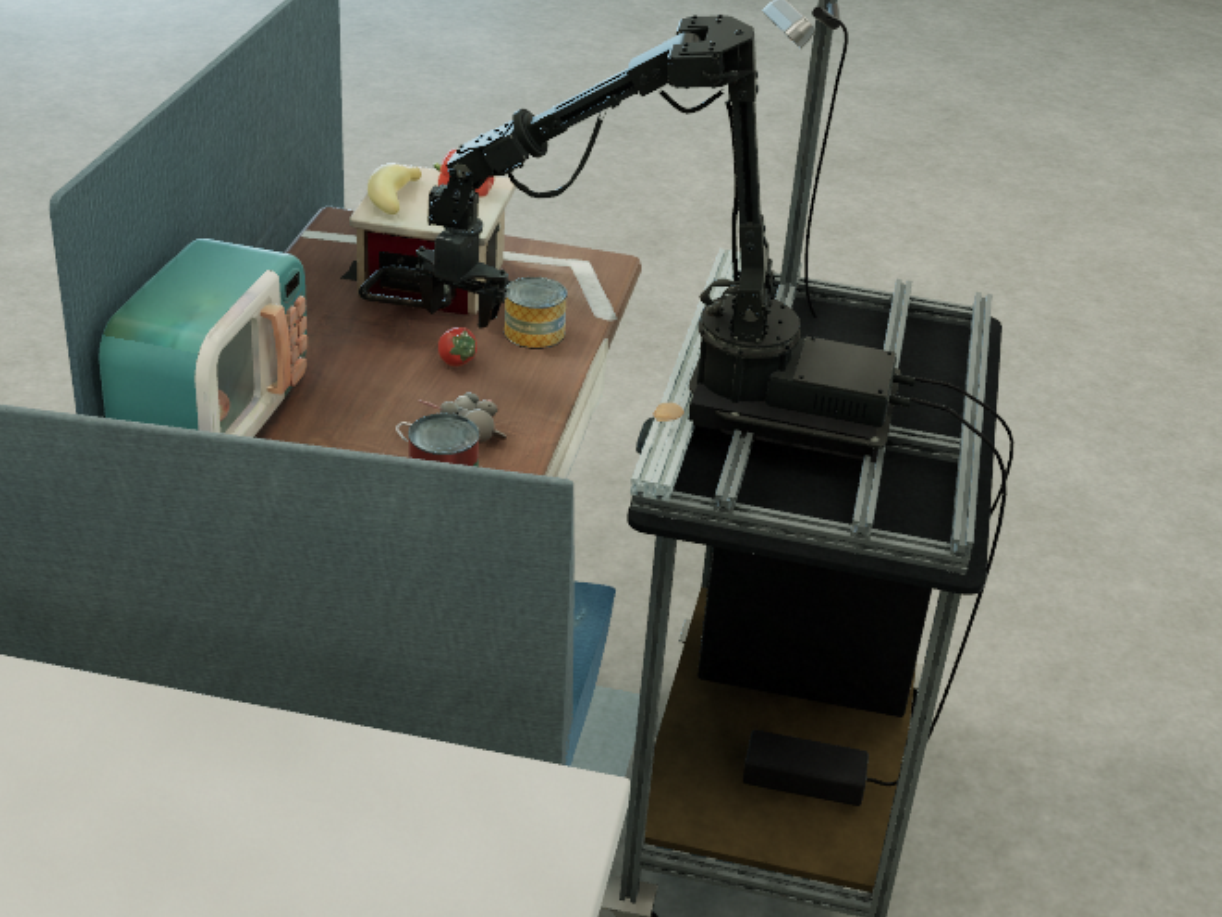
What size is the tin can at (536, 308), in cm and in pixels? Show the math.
Real size ~ 8.1 cm
Edge pixels: (536, 277), (536, 349)
Size in the image = 349 - 277 = 72 px
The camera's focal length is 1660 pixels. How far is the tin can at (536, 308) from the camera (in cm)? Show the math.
Distance = focal length * real size / size in the image = 1660 * 8.1 / 72 = 186.8 cm
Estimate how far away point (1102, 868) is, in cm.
209.2
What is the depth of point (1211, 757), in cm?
227.5
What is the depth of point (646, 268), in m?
3.309
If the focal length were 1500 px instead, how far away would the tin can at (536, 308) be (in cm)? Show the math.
Distance = focal length * real size / size in the image = 1500 * 8.1 / 72 = 168.8 cm
